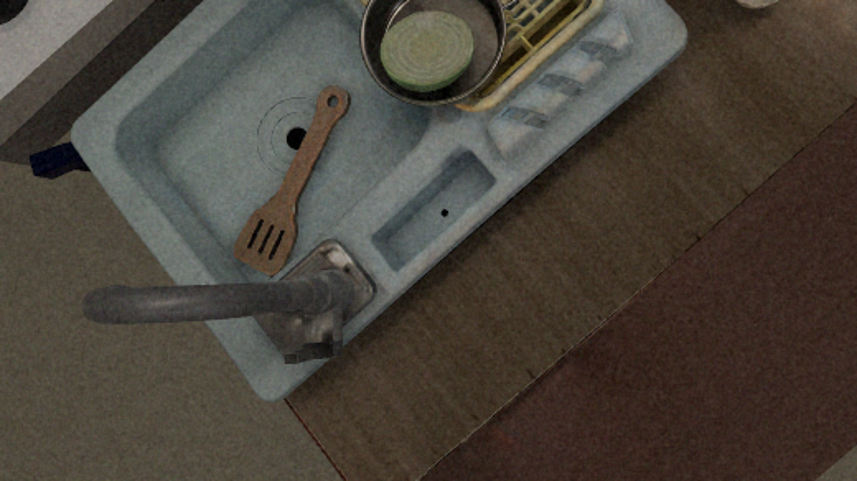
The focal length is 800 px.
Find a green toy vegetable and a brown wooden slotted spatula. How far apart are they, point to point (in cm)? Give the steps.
Green toy vegetable: at (412, 63), depth ≈ 52.0 cm
Brown wooden slotted spatula: at (256, 252), depth ≈ 62.8 cm
Gap across the image ≈ 18.8 cm
Depth gap = 62.8 − 52.0 = 10.8 cm
Total distance = √(gap across the image² + depth gap²) = √(18.8² + 10.8²) = 21.7 cm
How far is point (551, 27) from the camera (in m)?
0.588
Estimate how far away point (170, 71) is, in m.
0.603
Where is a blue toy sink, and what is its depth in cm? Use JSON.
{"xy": [406, 208], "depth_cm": 56.7}
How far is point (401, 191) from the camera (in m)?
0.560
